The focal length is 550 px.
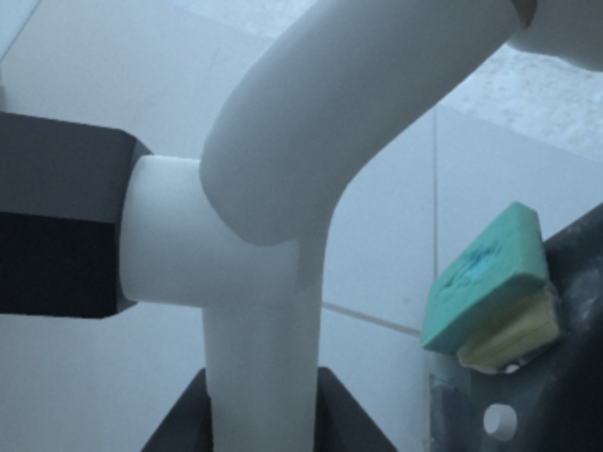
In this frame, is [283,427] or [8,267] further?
[283,427]

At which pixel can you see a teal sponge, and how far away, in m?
[473, 297], 0.402 m

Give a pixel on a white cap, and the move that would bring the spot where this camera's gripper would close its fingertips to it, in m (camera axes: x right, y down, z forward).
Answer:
(506, 424), offset (0.153, 0.110, 0.296)

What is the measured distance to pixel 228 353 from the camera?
79 millimetres

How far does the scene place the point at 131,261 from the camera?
6.8 centimetres

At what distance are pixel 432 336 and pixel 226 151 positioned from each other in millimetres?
390

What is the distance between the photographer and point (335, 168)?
6.6cm

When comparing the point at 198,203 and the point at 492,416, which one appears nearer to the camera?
the point at 198,203

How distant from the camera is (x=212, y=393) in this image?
0.086 metres

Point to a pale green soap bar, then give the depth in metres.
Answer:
(544, 322), 0.372 metres

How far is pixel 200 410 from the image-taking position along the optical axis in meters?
0.083

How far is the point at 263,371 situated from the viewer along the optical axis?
7.9 centimetres

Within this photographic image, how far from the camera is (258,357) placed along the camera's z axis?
0.078 meters

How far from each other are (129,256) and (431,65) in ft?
0.140

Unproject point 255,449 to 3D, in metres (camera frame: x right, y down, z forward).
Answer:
(-0.007, 0.036, 0.086)

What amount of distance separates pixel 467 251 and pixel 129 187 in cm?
41.6

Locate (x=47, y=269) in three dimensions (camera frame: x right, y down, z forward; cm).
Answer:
(-3.1, 0.5, 6.6)

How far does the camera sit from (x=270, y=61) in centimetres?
6.4

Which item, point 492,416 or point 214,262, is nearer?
point 214,262
